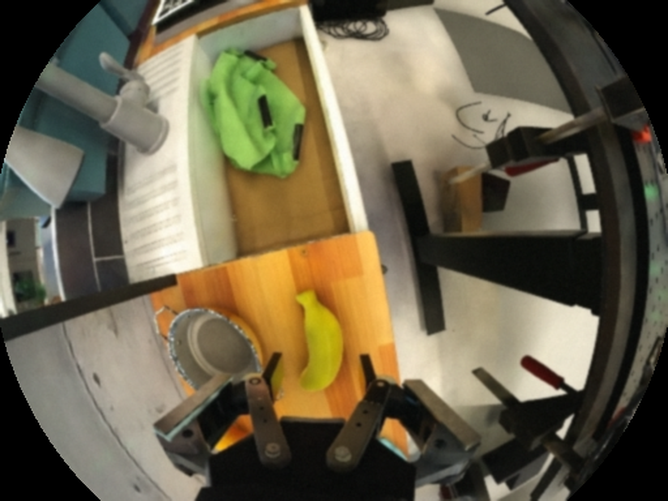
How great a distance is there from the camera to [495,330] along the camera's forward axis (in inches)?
30.94

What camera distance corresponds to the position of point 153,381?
0.167m

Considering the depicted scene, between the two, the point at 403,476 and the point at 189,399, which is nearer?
the point at 403,476

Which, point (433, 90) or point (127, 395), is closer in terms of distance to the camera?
point (127, 395)

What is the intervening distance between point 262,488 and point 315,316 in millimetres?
143

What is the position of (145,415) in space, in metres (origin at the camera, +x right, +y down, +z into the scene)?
(-0.184, 0.161, 0.137)

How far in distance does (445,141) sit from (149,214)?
90.0cm

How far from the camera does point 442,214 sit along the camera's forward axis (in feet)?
2.487

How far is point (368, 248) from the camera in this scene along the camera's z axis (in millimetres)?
199

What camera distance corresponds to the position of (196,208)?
20.5 cm

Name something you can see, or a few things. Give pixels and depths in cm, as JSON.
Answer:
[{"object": "green cloth", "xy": [249, 91], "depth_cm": 26.5}, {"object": "tap lever", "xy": [135, 76], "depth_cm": 13.6}, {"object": "dark rectangular box", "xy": [499, 193], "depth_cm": 63.9}, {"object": "yellow banana", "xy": [326, 352], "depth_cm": 17.1}]

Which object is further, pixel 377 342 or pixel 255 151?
pixel 255 151

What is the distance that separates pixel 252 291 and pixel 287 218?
0.113 meters

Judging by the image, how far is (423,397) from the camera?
9.7 centimetres

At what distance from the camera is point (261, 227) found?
11.42 inches

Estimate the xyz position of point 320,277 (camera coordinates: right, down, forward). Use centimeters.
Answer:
(-1.2, 2.3, 20.0)

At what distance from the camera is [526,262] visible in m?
0.246

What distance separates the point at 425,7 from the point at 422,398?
5.085 ft
